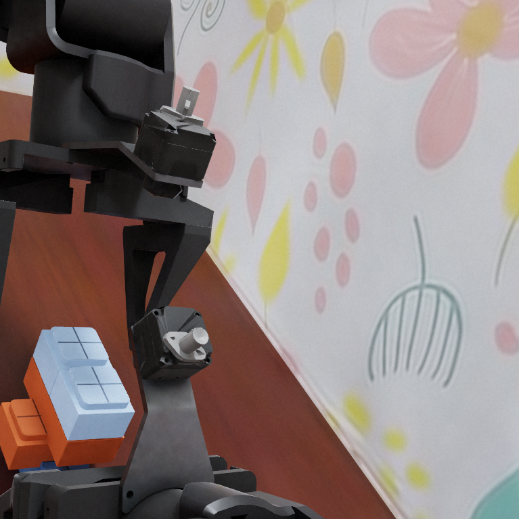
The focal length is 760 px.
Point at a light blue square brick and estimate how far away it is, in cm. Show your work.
Pixel: (74, 403)
Edges: (52, 405), (129, 400)
Span in the image = sqrt((129 - 52)**2 + (405 - 400)**2) = 77 px
Physical span ~ 4.2 cm
Depth = focal length * physical span / span in the image = 760 * 4.2 / 77 = 41.5 cm
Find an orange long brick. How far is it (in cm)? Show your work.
Pixel: (32, 446)
Edges: (10, 401), (34, 467)
Span in the image = sqrt((34 - 10)**2 + (467 - 401)**2) = 70 px
Physical span ~ 3.8 cm
Depth = focal length * physical span / span in the image = 760 * 3.8 / 70 = 41.3 cm
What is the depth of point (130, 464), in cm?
31.5
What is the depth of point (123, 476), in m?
0.316
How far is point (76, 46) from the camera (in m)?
0.367
